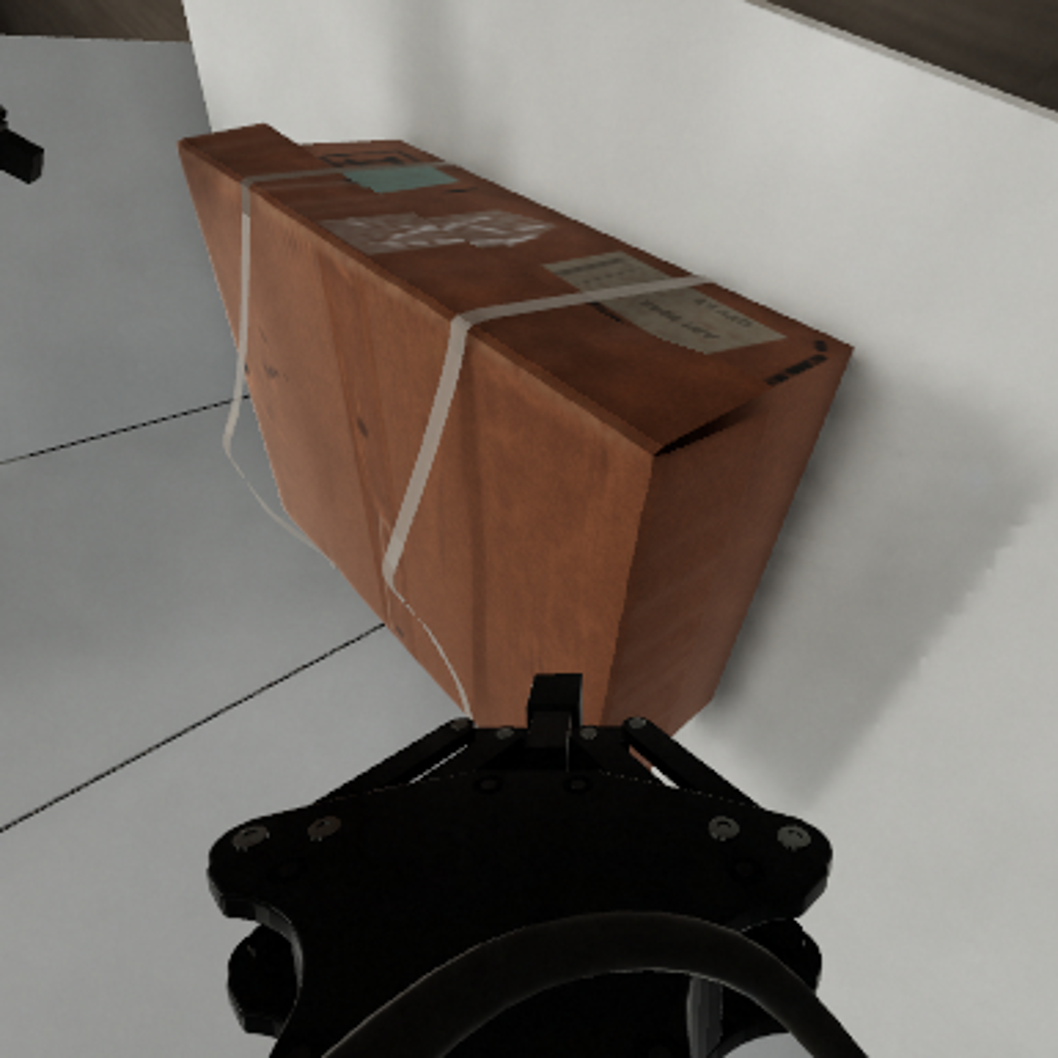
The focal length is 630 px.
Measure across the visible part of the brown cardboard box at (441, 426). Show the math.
Real size: about 30.1 cm
Endpoints: (363, 601), (541, 206)
Apparent size = sqrt((541 - 363)^2 + (601 - 206)^2) = 433 px
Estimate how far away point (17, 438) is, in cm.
73.7
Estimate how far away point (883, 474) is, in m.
0.300
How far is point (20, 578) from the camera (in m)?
0.686
